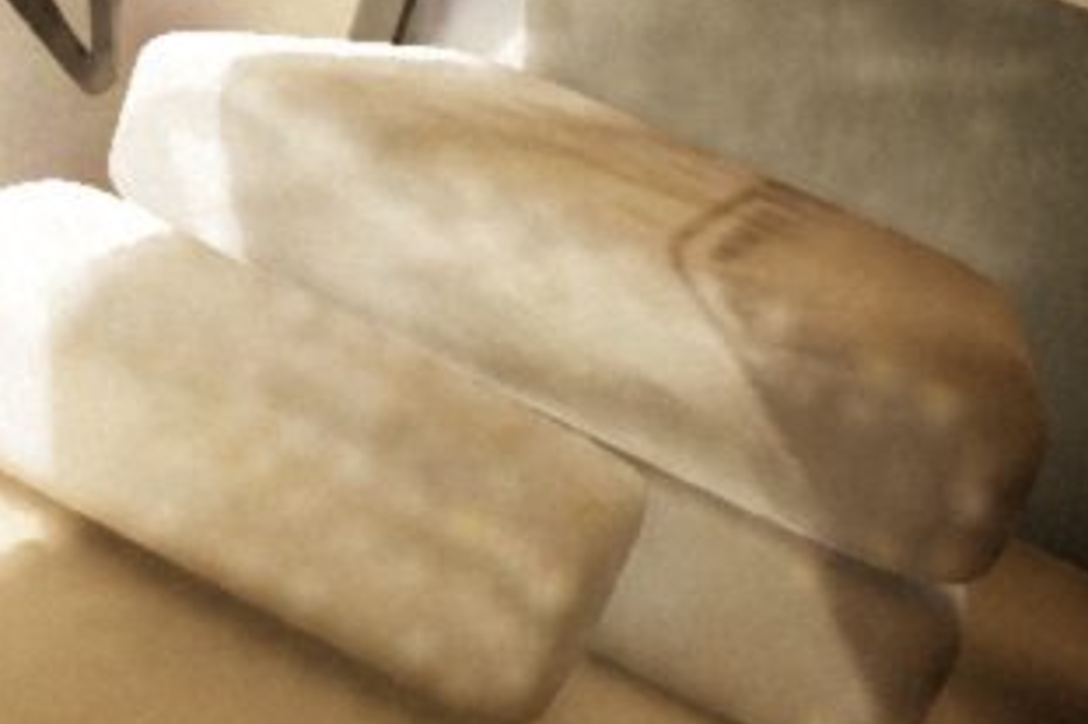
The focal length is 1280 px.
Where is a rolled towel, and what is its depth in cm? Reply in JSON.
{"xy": [432, 505], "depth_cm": 31.8}
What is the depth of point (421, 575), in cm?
31.9
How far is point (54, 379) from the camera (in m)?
0.341
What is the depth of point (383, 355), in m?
0.361
